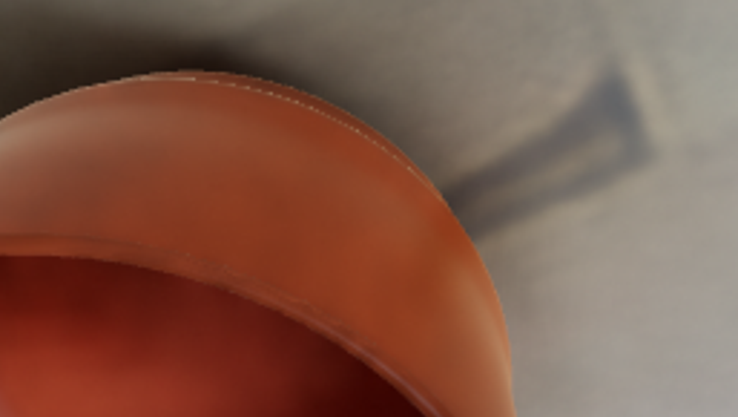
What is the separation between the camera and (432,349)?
102mm

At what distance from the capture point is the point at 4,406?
0.511ft

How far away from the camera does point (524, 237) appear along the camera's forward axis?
0.479ft

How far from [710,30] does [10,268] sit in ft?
0.268

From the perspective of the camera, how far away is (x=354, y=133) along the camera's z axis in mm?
128

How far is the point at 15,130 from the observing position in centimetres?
12.3

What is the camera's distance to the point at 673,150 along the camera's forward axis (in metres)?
0.139

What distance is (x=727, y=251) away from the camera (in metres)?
0.144

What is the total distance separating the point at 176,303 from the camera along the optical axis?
0.484 ft

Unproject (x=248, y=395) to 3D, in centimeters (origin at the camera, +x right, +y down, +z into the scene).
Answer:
(-1.4, 2.2, 15.2)

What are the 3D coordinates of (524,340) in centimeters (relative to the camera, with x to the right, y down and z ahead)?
(1.9, 1.6, 15.2)

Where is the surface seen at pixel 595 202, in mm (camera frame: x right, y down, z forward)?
(26, -1, 143)

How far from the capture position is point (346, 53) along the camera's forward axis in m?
0.138
